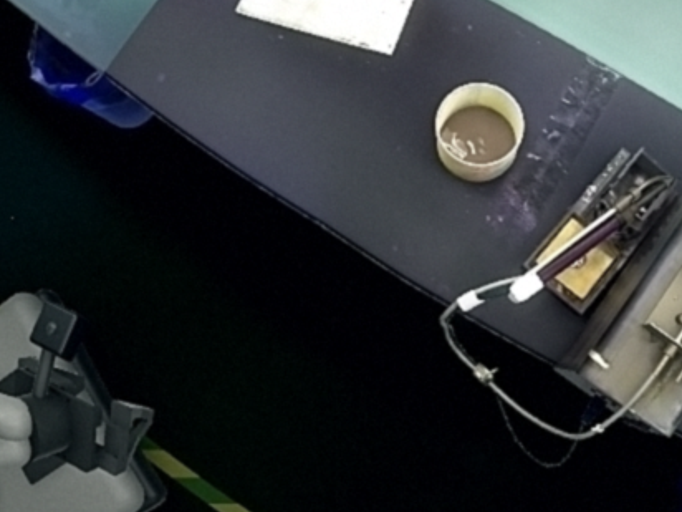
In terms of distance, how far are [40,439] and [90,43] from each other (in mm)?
452

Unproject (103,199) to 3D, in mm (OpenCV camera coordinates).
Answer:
(-537, -108, 1566)

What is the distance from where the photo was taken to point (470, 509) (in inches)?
53.64

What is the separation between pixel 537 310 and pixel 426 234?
13.2 cm

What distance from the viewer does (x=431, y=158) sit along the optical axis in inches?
28.22

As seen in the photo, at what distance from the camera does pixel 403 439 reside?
1.402 metres

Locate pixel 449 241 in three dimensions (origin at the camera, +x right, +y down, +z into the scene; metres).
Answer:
(0.106, -0.015, 0.702)

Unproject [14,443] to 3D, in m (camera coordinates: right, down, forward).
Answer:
(-0.285, 0.166, 0.570)

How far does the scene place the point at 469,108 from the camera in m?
0.715

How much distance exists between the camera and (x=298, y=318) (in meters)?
1.466

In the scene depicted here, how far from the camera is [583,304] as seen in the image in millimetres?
664

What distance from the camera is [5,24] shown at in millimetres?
1684

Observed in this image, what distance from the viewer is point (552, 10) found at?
73.0 centimetres

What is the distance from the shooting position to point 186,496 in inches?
56.95
